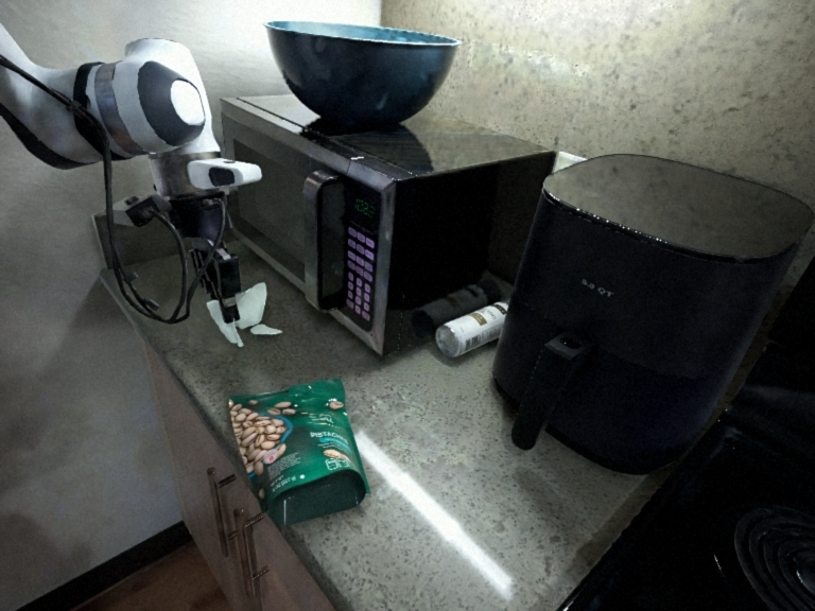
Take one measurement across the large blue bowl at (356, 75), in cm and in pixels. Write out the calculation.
True span: about 23.7 cm
Edges: (277, 66), (442, 84)
Apparent span = sqrt((442 - 277)^2 + (84 - 66)^2) = 166 px
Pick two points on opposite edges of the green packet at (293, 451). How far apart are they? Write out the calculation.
True span: about 12.9 cm
Edges: (245, 464), (354, 436)
Apparent span = sqrt((354 - 245)^2 + (464 - 436)^2) = 113 px
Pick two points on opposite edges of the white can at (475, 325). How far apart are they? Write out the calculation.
True span: about 5.2 cm
Edges: (470, 313), (483, 344)
Apparent span = sqrt((483 - 470)^2 + (344 - 313)^2) = 34 px
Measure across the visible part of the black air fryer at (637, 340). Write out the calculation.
True span: about 38.8 cm
Edges: (601, 466), (689, 164)
Apparent span = sqrt((689 - 601)^2 + (466 - 164)^2) = 315 px
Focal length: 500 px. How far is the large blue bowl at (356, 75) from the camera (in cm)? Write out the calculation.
Depth = focal length * true span / apparent span = 500 * 23.7 / 166 = 71.4 cm
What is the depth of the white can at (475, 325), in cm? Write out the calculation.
Depth = focal length * true span / apparent span = 500 * 5.2 / 34 = 76.5 cm
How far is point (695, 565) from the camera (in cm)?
44.5
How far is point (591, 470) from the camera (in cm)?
59.1
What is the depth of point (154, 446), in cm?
114.4
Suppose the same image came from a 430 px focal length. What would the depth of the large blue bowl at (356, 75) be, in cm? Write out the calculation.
Depth = focal length * true span / apparent span = 430 * 23.7 / 166 = 61.4 cm
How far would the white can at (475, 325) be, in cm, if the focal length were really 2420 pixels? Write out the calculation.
Depth = focal length * true span / apparent span = 2420 * 5.2 / 34 = 370.1 cm
